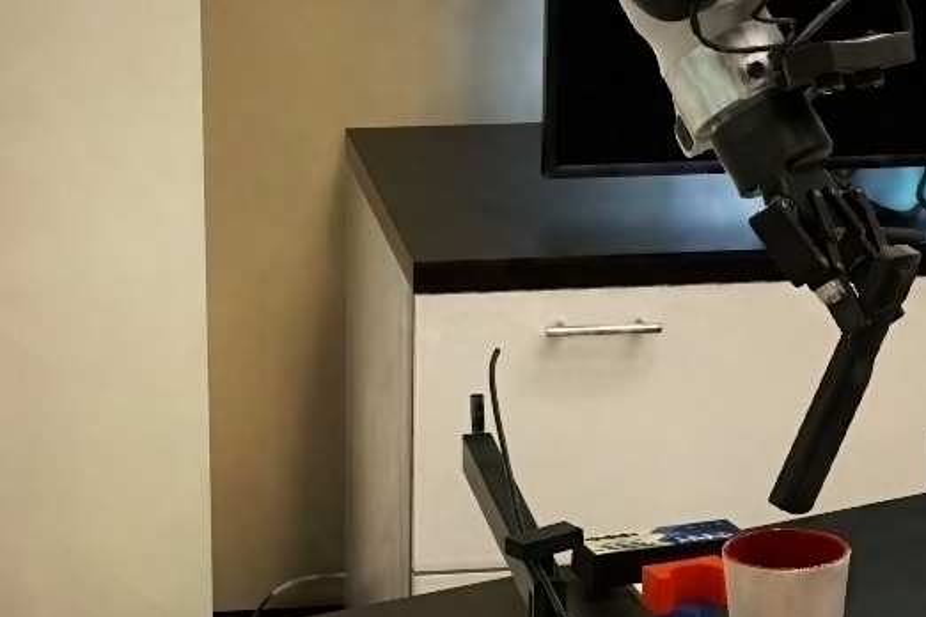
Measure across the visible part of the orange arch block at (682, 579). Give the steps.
Physical size ≈ 3.2 cm
Endpoints: (679, 560), (686, 602)
Size in the image = √((686 − 679)² + (602 − 560)²) = 43 px
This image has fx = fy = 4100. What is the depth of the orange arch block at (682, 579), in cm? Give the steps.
Depth = focal length × physical size / size in the image = 4100 × 3.2 / 43 = 305.1 cm
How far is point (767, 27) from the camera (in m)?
2.852
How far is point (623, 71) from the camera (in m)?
4.587
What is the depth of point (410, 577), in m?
4.543
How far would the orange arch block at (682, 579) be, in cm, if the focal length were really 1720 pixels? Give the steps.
Depth = focal length × physical size / size in the image = 1720 × 3.2 / 43 = 128.0 cm
